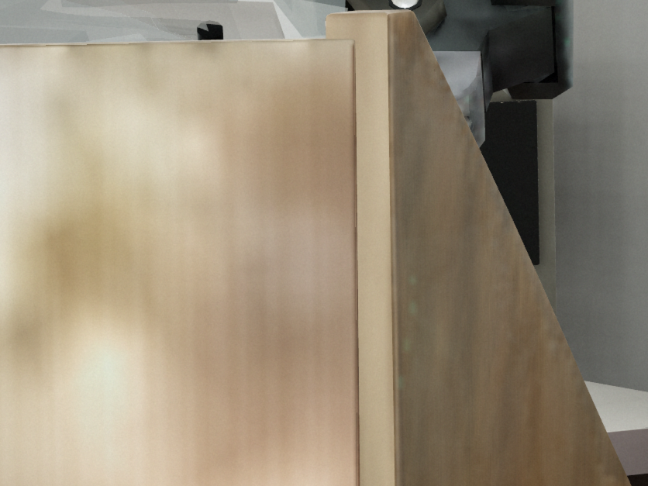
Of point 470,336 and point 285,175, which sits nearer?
point 285,175

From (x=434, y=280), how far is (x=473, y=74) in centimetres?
9.4

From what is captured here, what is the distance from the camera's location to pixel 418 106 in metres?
0.49

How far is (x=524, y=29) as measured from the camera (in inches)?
23.36

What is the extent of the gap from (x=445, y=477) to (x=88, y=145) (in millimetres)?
67

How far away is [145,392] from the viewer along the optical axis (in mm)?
481

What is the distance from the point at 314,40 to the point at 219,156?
1.9cm

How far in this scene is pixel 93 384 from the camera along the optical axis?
1.585ft

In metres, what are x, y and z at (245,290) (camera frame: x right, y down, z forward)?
(-0.010, 0.006, 0.477)

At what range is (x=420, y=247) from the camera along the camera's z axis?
488 mm

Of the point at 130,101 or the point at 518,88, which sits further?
the point at 518,88

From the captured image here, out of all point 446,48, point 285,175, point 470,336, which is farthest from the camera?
point 446,48

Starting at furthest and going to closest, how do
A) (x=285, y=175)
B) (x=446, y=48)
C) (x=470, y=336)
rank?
(x=446, y=48) → (x=470, y=336) → (x=285, y=175)

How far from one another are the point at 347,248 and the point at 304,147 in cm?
1.4

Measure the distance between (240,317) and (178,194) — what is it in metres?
0.02

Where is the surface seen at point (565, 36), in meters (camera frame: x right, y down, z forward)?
(0.038, -0.033, 0.598)

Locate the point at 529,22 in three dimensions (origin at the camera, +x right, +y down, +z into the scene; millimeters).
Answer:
(32, -35, 593)

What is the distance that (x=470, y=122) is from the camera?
0.59 metres

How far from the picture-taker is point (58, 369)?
19.06 inches

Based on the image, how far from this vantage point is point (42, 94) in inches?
18.96

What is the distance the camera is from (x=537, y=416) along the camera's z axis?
562 millimetres

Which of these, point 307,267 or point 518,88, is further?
point 518,88
